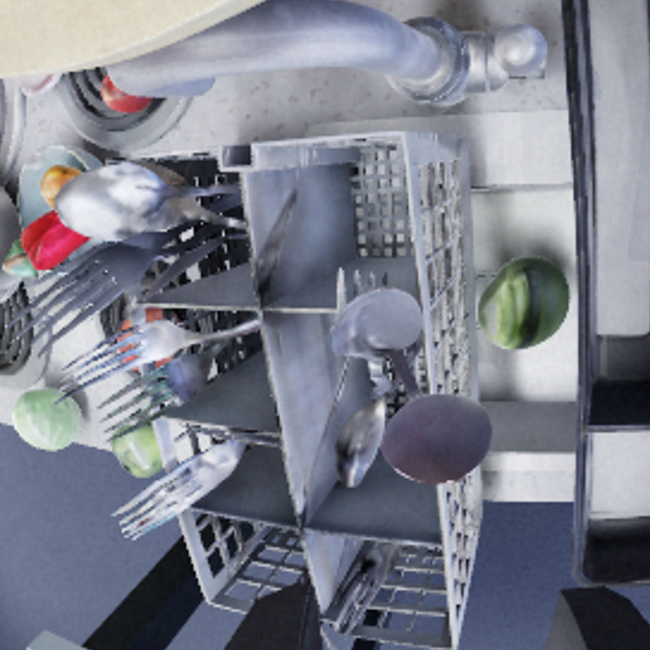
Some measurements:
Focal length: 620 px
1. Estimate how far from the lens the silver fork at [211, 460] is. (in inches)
Approx. 12.4 in.
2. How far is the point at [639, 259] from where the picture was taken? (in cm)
Approx. 30.0 cm.
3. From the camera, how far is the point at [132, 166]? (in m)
Approx. 0.257 m.
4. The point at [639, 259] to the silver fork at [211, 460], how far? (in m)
Approx. 0.250 m.
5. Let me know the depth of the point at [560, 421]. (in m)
Approx. 0.389 m.
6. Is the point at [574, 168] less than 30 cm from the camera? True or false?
True.
